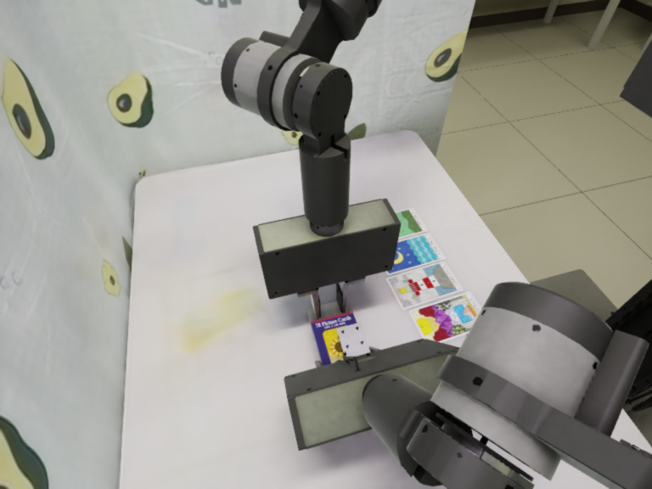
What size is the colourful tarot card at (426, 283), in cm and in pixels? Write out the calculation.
Physical span: about 10.1 cm
Edges: (393, 294), (453, 275)
Apparent span = sqrt((453 - 393)^2 + (294 - 275)^2) = 63 px
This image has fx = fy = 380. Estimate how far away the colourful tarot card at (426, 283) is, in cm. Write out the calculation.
Depth = focal length * physical span / apparent span = 380 * 10.1 / 63 = 60.9 cm
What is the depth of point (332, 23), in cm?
32.2
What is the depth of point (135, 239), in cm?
65.3
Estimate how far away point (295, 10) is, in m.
0.604
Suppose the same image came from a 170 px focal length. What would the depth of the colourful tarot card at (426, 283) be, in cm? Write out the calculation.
Depth = focal length * physical span / apparent span = 170 * 10.1 / 63 = 27.3 cm
